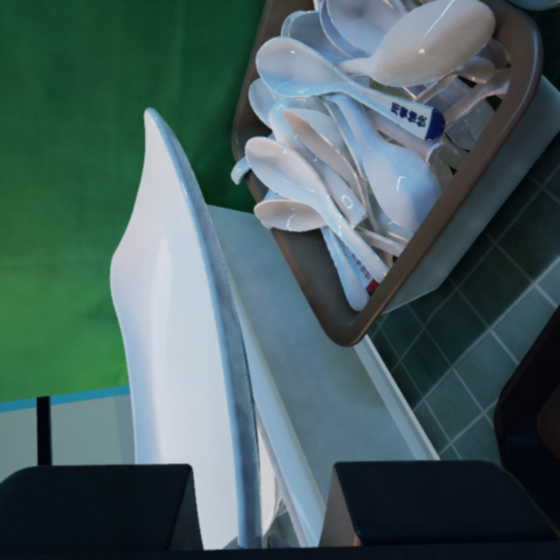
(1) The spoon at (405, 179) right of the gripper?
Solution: Yep.
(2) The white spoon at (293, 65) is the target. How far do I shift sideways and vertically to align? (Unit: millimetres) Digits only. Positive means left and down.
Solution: -32, -166
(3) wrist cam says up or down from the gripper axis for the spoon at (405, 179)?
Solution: up
